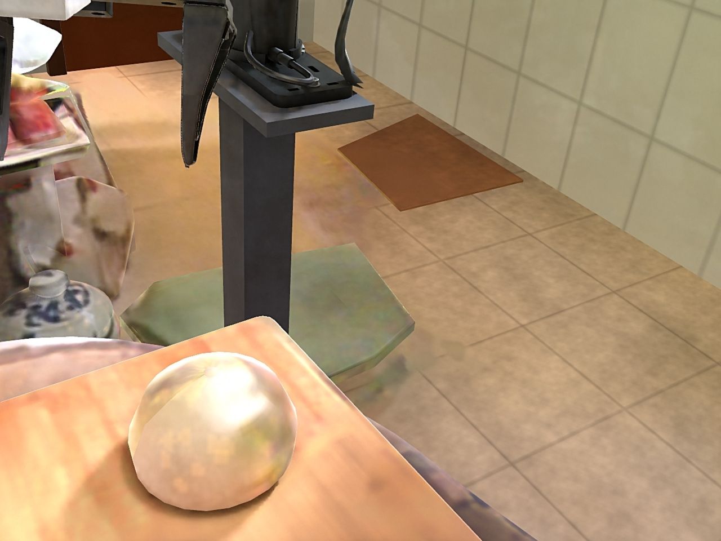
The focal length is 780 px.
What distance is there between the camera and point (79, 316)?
1.264 m

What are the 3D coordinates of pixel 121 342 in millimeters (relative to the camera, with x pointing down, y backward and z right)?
(35, -383, -117)

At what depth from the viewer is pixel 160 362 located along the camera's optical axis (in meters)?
0.354

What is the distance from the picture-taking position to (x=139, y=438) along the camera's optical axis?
0.939ft

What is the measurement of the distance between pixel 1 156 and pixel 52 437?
0.149 meters

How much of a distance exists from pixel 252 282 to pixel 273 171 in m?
0.117

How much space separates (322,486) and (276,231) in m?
0.459

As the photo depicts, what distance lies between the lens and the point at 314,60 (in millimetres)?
659

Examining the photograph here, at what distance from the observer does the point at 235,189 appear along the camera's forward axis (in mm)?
711

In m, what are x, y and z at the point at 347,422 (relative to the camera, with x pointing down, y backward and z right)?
(0.065, -0.332, -0.006)

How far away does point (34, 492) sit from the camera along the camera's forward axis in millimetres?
289

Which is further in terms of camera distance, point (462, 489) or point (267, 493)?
point (462, 489)

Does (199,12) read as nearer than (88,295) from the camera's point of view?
Yes

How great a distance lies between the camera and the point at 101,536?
0.903 ft

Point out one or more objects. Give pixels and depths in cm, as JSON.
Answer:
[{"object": "onion", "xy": [215, 451], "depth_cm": 27.5}]

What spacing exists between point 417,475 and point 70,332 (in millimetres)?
1054

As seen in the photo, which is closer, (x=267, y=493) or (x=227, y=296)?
(x=267, y=493)

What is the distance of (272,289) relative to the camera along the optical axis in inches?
30.49
